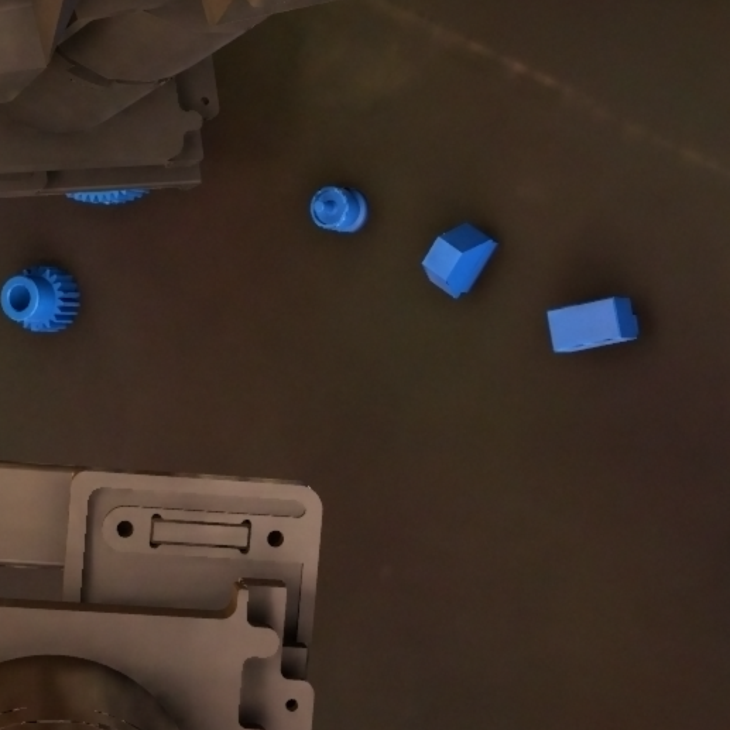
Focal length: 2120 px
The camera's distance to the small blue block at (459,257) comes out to 62.8 centimetres.
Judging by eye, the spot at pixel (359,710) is 67.2 centimetres from the camera.
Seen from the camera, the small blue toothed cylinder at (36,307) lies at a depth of 70.0 centimetres.
